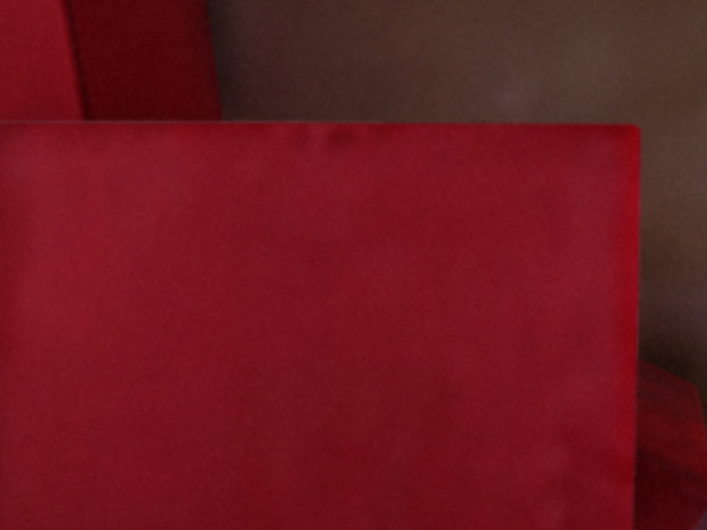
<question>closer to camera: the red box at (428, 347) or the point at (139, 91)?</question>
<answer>the red box at (428, 347)</answer>
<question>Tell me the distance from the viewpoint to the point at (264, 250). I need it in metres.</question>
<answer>0.105 metres</answer>
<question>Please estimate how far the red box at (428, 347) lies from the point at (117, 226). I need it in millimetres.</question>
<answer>33 millimetres</answer>
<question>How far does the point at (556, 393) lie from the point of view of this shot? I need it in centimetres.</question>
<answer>10.6 centimetres</answer>
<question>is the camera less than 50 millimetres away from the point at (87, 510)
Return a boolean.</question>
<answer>false</answer>
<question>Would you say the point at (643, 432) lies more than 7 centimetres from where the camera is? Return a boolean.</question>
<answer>true</answer>
